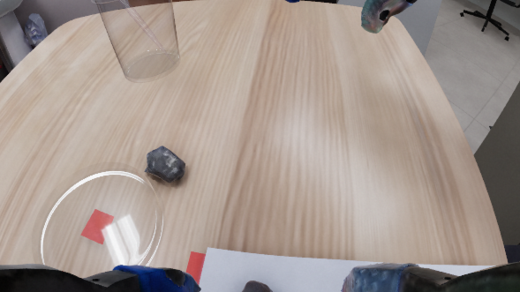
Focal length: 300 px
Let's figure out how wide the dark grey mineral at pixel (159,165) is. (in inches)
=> Approx. 0.8 inches
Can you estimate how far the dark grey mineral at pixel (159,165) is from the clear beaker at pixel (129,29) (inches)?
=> Approx. 5.3 inches
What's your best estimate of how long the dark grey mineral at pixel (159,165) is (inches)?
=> Approx. 1.1 inches
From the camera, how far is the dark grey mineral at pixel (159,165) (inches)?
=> Approx. 7.4 inches
